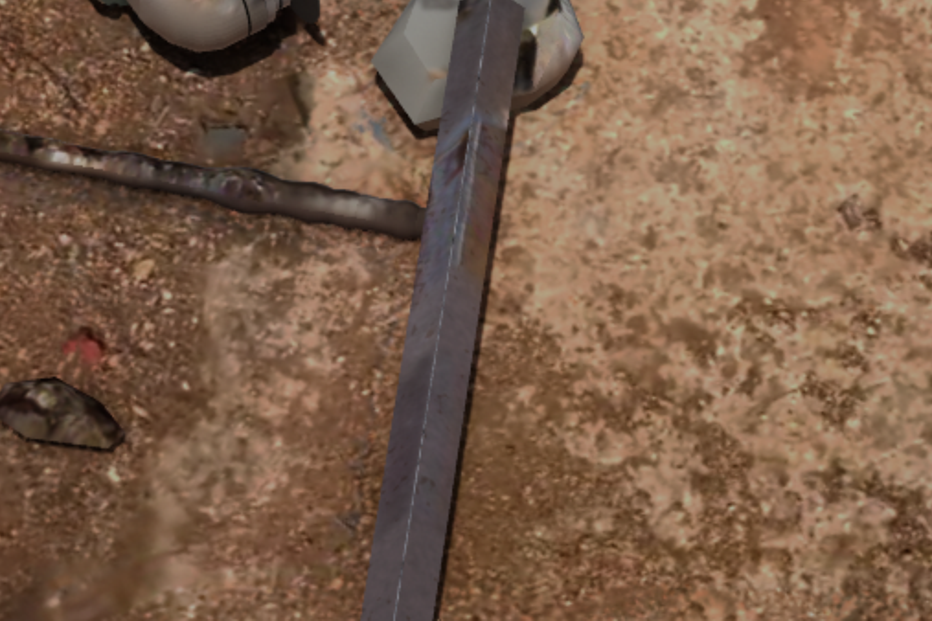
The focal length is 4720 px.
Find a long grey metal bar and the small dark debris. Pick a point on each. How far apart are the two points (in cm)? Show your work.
Long grey metal bar: at (489, 81), depth ≈ 235.6 cm
Small dark debris: at (85, 423), depth ≈ 229.5 cm
Gap in the image plane ≈ 25.8 cm
Depth gap = 235.6 - 229.5 = 6.1 cm
Distance = sqrt(gap in the image plane^2 + depth gap^2) = sqrt(25.8^2 + 6.1^2) = 26.5 cm
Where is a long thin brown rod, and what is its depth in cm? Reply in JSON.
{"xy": [261, 191], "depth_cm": 236.1}
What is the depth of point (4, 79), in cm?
241.6
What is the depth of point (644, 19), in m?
2.442
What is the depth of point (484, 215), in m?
2.323
